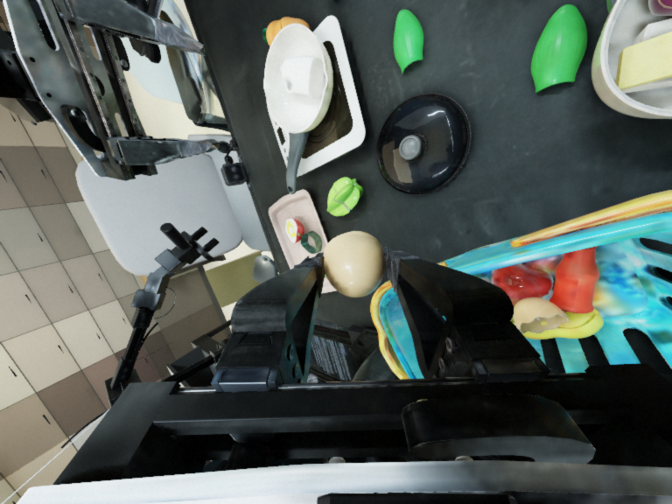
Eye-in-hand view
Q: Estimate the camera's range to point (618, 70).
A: 157 mm
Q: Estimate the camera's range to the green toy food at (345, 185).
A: 328 mm
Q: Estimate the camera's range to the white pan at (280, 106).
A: 334 mm
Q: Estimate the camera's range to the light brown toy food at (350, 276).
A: 122 mm
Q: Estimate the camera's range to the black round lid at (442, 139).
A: 249 mm
